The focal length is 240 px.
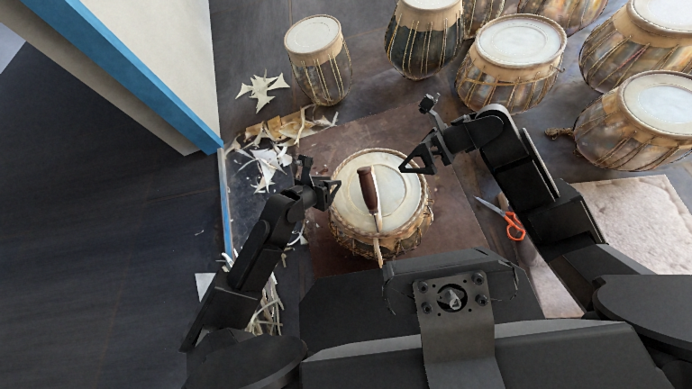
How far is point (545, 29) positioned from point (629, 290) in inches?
39.93

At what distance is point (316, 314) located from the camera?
662 millimetres

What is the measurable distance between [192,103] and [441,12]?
1.196 m

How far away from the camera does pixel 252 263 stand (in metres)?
0.506

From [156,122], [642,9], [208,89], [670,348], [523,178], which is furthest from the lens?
[208,89]

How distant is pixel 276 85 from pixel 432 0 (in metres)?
0.911

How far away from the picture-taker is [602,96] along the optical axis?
0.837m

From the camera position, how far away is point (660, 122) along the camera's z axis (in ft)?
2.249

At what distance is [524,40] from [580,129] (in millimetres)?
371

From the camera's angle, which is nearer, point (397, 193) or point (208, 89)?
point (397, 193)

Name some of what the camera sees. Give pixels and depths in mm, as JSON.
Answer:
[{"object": "brown-grey drum", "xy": [652, 104], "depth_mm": 710}, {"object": "orange-handled scissors", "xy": [503, 212], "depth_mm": 866}, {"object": "awl", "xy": [369, 183], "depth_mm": 578}]

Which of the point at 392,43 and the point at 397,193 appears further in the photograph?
the point at 392,43

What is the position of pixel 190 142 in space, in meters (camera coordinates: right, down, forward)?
(-0.830, -0.277, 1.293)

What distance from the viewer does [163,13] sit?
1247 mm

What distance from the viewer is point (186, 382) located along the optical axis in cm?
22.7

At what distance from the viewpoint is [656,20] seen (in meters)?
0.773

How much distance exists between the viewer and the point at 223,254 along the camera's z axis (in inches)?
40.04

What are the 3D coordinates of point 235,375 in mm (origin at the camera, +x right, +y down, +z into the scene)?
(-101, 167, 222)
